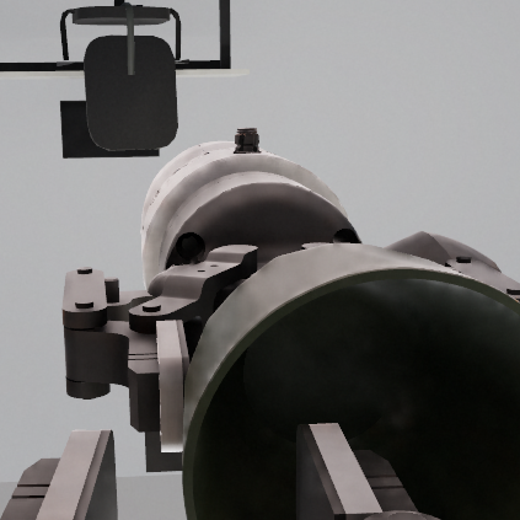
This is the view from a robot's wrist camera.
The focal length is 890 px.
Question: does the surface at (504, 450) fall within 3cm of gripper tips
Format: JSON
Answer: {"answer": false}

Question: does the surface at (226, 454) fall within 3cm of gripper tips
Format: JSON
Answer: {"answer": false}

